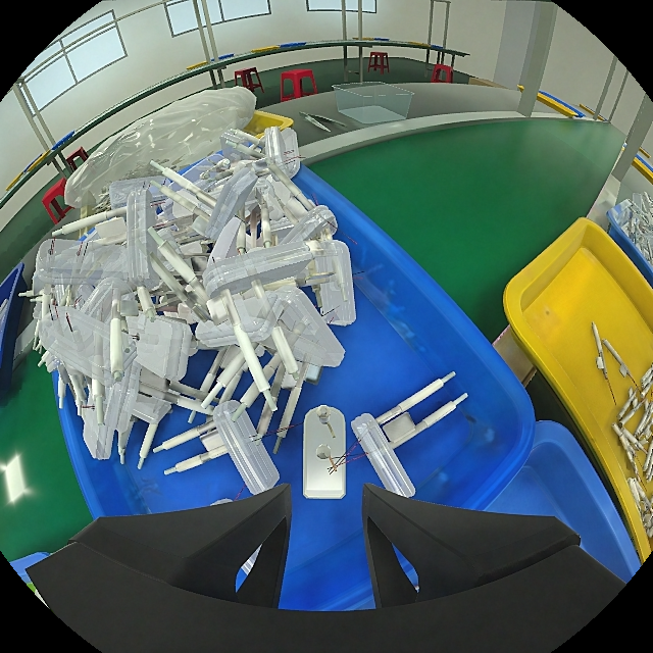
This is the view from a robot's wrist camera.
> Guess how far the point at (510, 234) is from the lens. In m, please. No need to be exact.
0.25 m
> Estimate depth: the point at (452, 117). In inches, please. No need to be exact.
16 in
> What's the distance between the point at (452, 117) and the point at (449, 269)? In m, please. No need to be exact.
0.44 m
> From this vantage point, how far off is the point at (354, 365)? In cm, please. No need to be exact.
16 cm
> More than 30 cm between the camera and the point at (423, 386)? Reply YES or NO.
NO
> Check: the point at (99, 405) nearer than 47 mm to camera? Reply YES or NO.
NO
